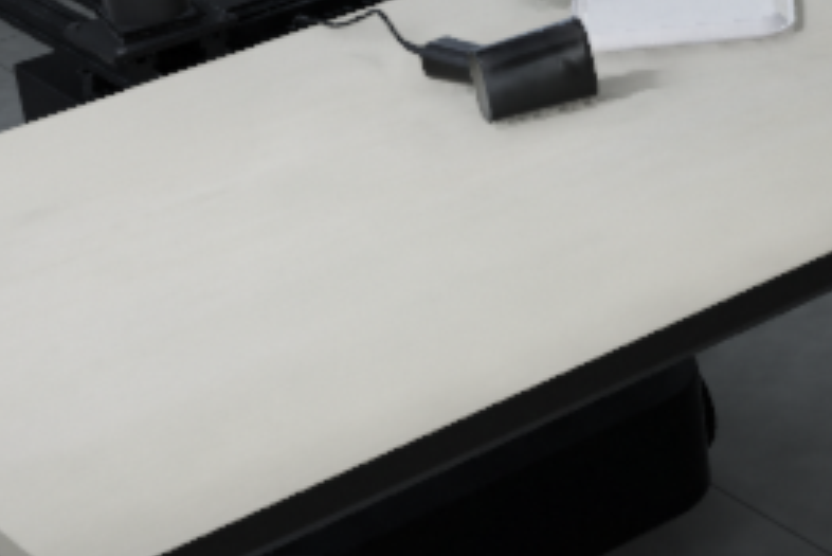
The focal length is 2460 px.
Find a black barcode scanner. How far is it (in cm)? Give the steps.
Pixel: (493, 74)
Edges: (504, 38), (516, 117)
Apparent size = √((516 - 504)² + (117 - 38)²) = 80 px
Actual size ≈ 6.4 cm
Distance = focal length × actual size / apparent size = 2460 × 6.4 / 80 = 196.8 cm
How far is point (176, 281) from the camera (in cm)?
177.3
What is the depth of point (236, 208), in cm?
188.1
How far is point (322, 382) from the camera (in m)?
1.602
